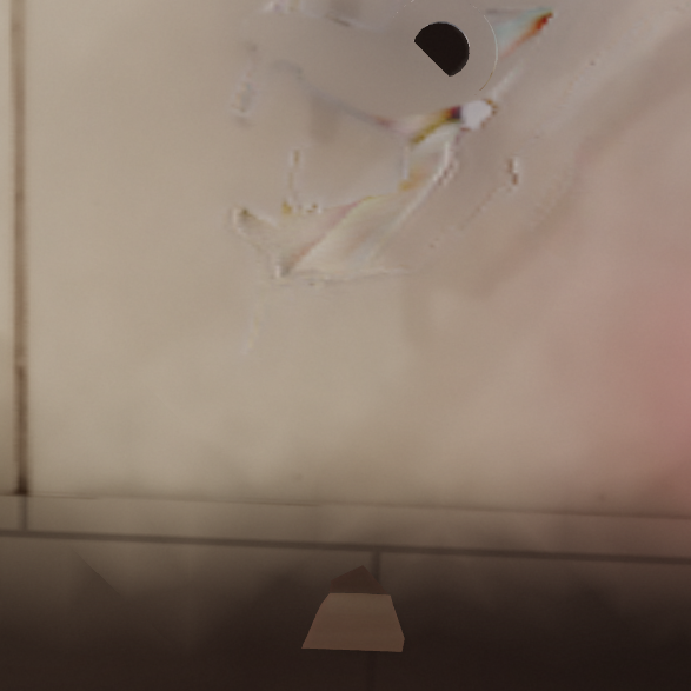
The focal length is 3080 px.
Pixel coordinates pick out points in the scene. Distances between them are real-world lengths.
Prompt: Pixel (373, 638) to pixel (433, 46), how far? Tell me briefly.
Response: It comes to 0.9 feet.

Prompt: Report the depth value at pixel (377, 633). Tell me briefly.
Response: 4.5 feet from the camera.

Prompt: What depth does the camera see pixel (333, 613) at? Tell me briefly.
Response: It's roughly 4.5 feet from the lens.

Prompt: So how far is pixel (456, 71) from pixel (377, 633)? Tell me briefly.
Response: Best guess: 0.9 feet.

Prompt: How far is pixel (463, 32) from pixel (333, 613)? Tell me briefly.
Response: Just about 0.9 feet.

Prompt: i need the depth for pixel (373, 638)
Tell me briefly.
Response: Close to 4.5 feet.

Prompt: depth of pixel (433, 46)
Tell me briefly.
Response: 4.2 feet from the camera.

